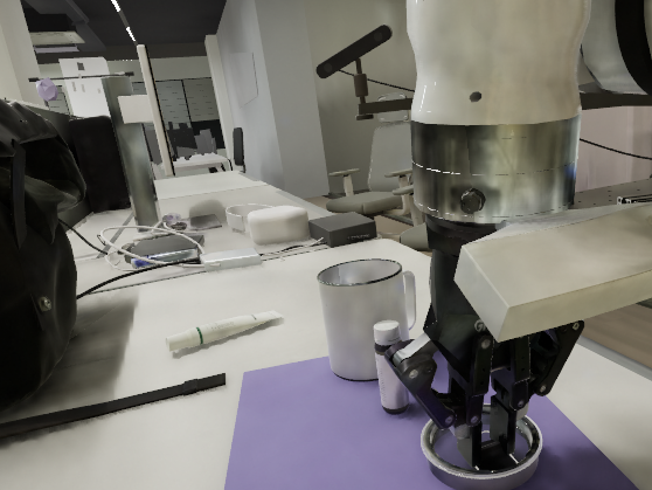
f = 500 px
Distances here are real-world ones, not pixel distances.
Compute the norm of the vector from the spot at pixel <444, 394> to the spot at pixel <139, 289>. 749 millimetres.
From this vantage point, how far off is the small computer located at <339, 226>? 1077 millimetres.
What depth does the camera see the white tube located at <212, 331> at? 637 millimetres.
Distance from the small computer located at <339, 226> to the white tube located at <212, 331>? 494 millimetres.
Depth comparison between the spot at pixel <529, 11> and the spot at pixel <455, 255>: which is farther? The spot at pixel <455, 255>.
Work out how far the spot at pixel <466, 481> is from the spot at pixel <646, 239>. 195 millimetres.
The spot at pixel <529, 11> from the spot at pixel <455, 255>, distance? 119 millimetres.
